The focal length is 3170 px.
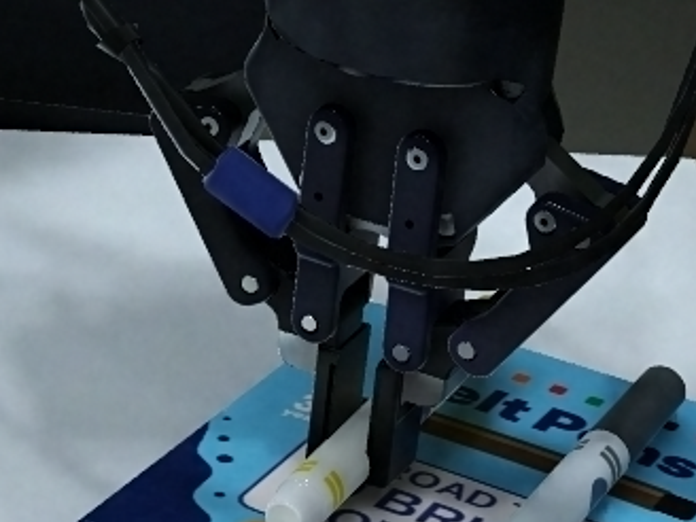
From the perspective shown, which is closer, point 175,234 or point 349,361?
point 349,361

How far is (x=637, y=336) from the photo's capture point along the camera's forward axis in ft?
3.28

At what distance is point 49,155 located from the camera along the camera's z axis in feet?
3.53

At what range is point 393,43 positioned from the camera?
0.76 m

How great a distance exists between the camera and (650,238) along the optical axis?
41.84 inches

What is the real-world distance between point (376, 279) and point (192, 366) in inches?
3.45

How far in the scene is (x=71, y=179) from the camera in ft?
3.48

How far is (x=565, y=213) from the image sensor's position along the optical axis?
0.79 meters

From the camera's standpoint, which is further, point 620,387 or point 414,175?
point 620,387

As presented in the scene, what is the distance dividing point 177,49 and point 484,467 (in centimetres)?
31.6

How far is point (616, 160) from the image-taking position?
1115 mm

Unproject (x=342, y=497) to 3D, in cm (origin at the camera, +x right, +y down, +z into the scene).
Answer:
(-0.1, 6.2, 83.1)

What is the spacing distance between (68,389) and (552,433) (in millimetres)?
145

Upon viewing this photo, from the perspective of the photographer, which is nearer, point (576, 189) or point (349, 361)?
point (576, 189)

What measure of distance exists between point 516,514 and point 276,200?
0.427 ft

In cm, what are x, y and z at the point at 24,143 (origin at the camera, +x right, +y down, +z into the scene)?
(-11.0, -4.0, 108.2)

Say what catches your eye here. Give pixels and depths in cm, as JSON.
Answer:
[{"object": "yellow marker", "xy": [308, 489], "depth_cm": 82.0}]

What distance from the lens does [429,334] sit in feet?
2.69
